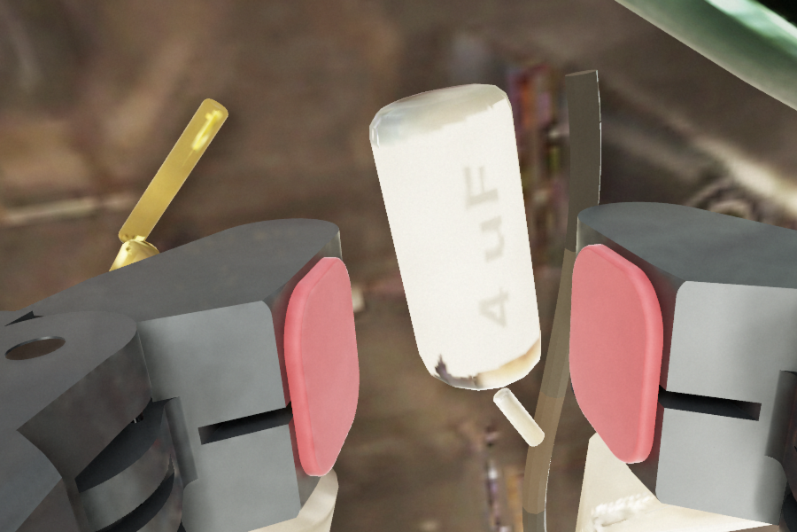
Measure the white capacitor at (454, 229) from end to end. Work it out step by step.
True size ≈ 6.1 cm
Opposite edges: (436, 89), (476, 389)
Size in the image = √((476 - 436)² + (389 - 89)²) = 303 px
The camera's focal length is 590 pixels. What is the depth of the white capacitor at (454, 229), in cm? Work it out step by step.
Distance = focal length · true size / size in the image = 590 · 6.1 / 303 = 11.9 cm
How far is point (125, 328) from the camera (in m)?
0.071
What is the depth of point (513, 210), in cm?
11.5
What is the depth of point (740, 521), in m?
0.135
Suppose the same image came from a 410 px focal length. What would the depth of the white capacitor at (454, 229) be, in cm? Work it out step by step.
Distance = focal length · true size / size in the image = 410 · 6.1 / 303 = 8.3 cm
